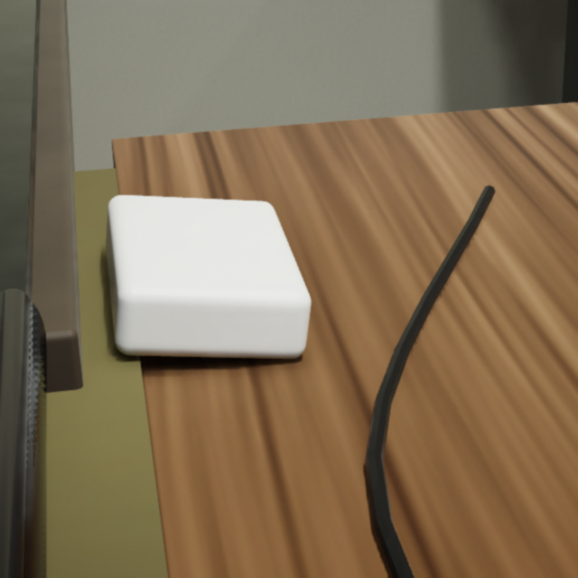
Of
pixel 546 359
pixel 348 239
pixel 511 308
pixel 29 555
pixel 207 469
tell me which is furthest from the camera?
pixel 348 239

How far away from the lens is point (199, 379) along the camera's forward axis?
0.347m

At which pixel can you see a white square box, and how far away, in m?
(153, 245), 0.364 m

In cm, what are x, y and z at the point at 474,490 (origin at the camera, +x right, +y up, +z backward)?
(4.1, -4.5, -29.8)

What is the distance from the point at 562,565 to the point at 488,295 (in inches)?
4.99

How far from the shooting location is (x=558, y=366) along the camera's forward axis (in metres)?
0.348

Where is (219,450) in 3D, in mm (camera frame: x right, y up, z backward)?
(-16, -38, -316)

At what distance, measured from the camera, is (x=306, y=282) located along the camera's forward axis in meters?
0.399

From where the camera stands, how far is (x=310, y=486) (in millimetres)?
301

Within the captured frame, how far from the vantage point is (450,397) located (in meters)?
0.335

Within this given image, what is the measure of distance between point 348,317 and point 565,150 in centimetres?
15.8

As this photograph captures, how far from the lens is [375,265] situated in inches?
16.11

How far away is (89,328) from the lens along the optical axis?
36.4cm

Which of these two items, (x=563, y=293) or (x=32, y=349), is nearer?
(x=32, y=349)

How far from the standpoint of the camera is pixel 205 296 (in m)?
0.341

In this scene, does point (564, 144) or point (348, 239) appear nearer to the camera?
point (348, 239)

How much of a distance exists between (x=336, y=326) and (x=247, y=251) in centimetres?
3.2

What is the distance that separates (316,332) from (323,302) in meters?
0.019
